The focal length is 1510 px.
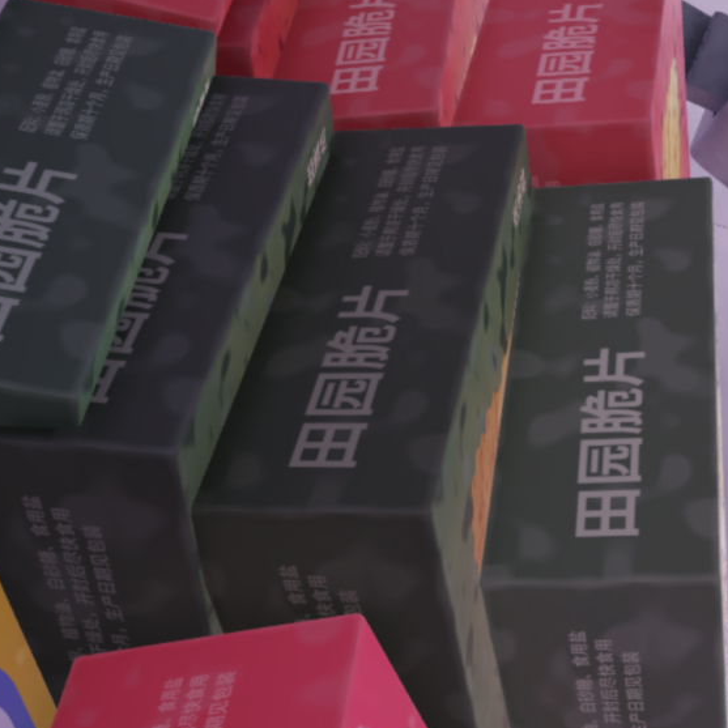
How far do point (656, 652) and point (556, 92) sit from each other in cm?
11.9

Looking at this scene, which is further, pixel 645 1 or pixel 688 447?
pixel 645 1

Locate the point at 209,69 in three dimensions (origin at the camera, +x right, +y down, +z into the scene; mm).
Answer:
(-25, -48, 255)

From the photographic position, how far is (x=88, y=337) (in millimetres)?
198

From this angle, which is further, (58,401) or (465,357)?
(465,357)

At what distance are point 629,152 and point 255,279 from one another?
8.6 cm

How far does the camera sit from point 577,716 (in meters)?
0.214

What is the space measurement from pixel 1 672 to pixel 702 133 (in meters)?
0.293

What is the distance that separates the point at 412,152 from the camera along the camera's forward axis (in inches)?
10.11

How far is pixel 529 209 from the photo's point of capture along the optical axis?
0.861ft

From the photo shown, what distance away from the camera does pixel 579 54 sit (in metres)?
0.291

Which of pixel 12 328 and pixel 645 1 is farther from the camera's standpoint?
pixel 645 1

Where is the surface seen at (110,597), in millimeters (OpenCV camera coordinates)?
(-35, 32, 208)

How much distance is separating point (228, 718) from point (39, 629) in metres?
0.049

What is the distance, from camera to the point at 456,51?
11.57 inches

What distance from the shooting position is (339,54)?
11.30 inches

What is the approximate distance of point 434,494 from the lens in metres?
0.190

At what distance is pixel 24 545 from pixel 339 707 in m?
0.056

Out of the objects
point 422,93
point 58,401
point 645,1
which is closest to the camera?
point 58,401

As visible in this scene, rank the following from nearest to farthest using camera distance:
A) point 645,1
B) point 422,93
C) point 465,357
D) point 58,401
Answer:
point 58,401 < point 465,357 < point 422,93 < point 645,1

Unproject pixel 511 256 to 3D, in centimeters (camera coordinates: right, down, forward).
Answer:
(2.4, -1.7, 24.5)

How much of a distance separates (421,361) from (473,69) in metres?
0.100

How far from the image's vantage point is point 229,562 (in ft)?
0.658
